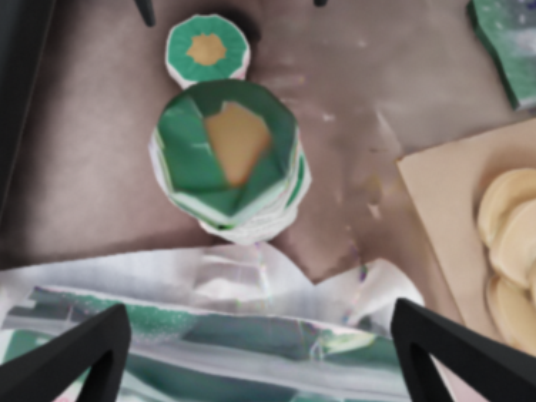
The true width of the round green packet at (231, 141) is 96 millimetres.
